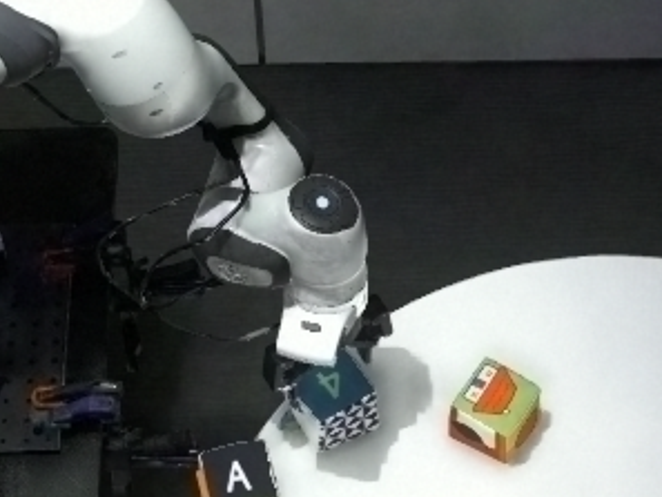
(1) How far does the camera sit from the spot at pixel x=170, y=148, in meters? A rough figure will do.
Solution: 3.6
(2) How far does the camera sit from the block @ x=226, y=489, in meters? A rough figure will do.
Solution: 2.4
(3) How far does the camera sit from the spot at pixel x=14, y=39, in meters? A rough figure will do.
Solution: 1.9
